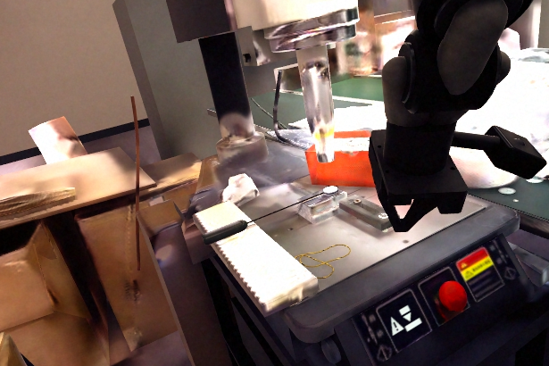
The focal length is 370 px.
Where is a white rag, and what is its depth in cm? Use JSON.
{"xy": [238, 189], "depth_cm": 69.7}
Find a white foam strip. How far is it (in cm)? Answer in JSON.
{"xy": [271, 292], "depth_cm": 42.3}
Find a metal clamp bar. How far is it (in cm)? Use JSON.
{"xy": [378, 220], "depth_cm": 51.3}
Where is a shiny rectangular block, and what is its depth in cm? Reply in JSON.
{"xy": [311, 211], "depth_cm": 58.1}
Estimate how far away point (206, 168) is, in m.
0.899
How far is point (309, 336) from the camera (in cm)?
39.6
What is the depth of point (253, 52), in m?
0.528
